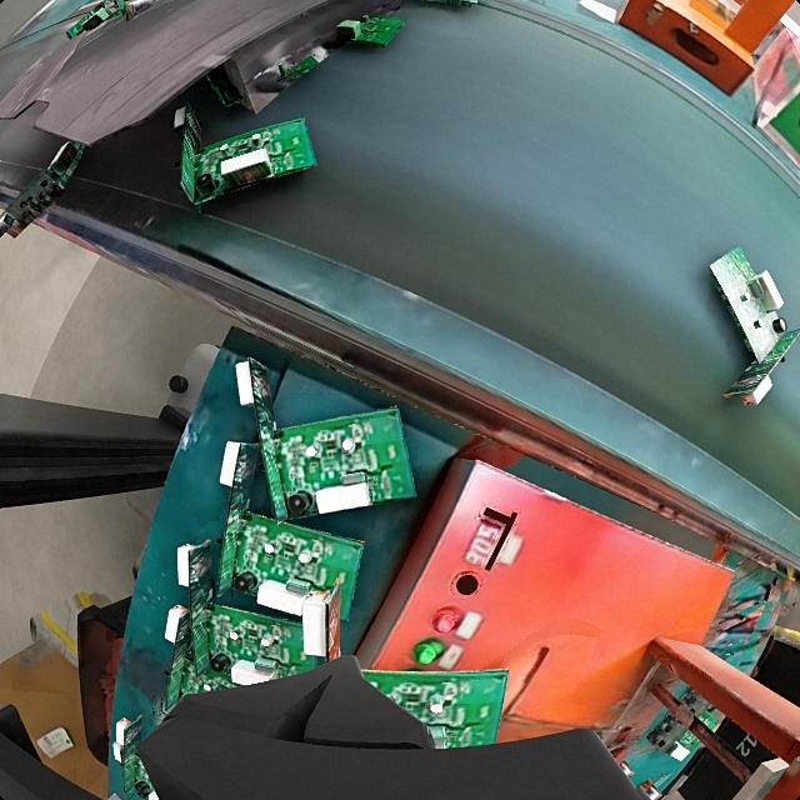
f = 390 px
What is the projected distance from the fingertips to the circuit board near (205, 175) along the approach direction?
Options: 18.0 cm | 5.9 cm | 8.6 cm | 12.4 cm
5.9 cm
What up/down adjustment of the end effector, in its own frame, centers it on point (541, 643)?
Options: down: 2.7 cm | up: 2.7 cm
down: 2.7 cm
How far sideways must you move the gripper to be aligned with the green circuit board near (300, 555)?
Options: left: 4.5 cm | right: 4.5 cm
left: 4.5 cm
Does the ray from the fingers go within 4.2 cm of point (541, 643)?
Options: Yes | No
No
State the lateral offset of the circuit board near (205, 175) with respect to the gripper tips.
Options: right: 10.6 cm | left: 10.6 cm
left: 10.6 cm
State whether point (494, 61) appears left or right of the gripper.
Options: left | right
right
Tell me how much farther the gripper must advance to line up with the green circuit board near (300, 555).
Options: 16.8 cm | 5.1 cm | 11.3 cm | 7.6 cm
11.3 cm
